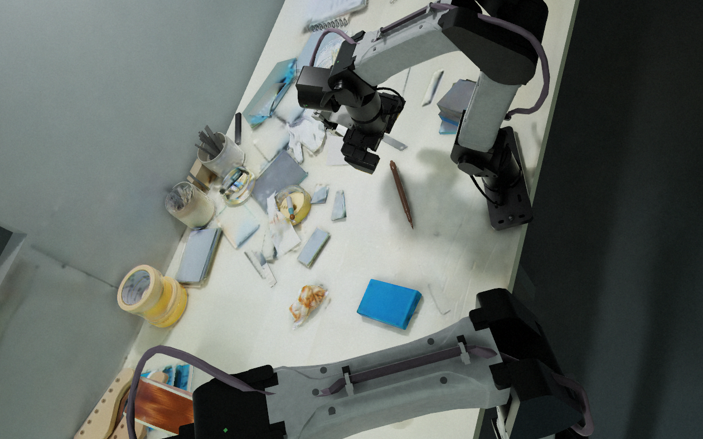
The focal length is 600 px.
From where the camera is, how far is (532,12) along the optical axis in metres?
0.712

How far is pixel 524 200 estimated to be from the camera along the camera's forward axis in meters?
1.006

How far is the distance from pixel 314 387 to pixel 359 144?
0.628 meters

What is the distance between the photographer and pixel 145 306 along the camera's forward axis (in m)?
1.219

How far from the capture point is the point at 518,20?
706 millimetres

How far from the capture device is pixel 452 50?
0.744 m

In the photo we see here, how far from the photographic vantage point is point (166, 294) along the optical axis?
49.37 inches

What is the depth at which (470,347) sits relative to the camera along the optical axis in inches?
17.48

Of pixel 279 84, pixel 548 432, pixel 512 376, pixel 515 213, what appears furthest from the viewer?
pixel 279 84

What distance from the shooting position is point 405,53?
0.784 meters

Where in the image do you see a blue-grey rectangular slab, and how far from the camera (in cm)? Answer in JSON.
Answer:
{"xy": [194, 243], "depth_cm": 134.7}

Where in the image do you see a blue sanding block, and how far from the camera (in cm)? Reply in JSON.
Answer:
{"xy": [389, 306], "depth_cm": 103.0}

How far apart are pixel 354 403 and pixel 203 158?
3.481 feet

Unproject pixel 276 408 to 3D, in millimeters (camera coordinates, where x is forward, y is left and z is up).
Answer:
(446, 56, -141)

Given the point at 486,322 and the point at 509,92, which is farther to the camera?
the point at 509,92

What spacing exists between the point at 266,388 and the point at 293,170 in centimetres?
89.2

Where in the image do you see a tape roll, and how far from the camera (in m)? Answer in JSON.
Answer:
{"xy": [306, 206], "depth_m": 1.232}

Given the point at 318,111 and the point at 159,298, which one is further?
the point at 159,298

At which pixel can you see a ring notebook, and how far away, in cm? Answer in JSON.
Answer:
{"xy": [345, 3], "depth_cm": 148.4}

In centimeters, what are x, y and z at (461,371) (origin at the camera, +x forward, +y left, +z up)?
(44.4, -8.2, -11.3)

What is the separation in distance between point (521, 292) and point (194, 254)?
898mm
